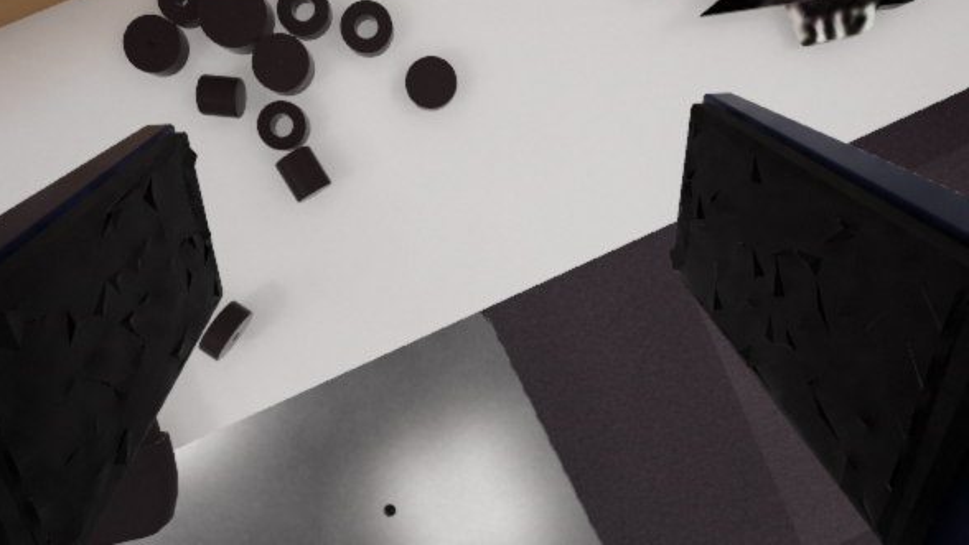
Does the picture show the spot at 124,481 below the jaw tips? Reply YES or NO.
YES.
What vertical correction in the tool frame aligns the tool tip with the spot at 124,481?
150 millimeters down.
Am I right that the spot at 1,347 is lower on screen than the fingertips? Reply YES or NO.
YES.
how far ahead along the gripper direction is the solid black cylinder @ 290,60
165 millimeters.
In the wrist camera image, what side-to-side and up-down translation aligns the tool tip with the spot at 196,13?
88 millimeters to the left, 8 millimeters up.
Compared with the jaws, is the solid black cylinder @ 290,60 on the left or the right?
Left.
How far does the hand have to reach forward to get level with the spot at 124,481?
98 millimeters.
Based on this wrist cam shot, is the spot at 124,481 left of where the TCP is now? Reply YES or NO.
YES.
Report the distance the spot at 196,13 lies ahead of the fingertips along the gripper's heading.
176 millimeters.
